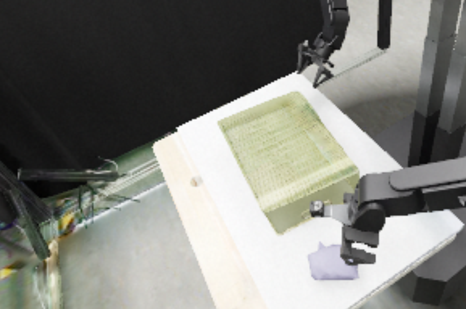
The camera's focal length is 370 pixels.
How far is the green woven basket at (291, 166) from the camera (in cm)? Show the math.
Physical size ≈ 26.7 cm
Edge pixels: (246, 180), (332, 135)
Apparent size = sqrt((332 - 246)^2 + (180 - 135)^2) = 97 px
Depth = focal length * physical size / apparent size = 370 * 26.7 / 97 = 101.8 cm
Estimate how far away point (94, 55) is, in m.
1.715
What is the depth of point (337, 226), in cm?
95.9
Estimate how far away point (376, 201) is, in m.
0.638
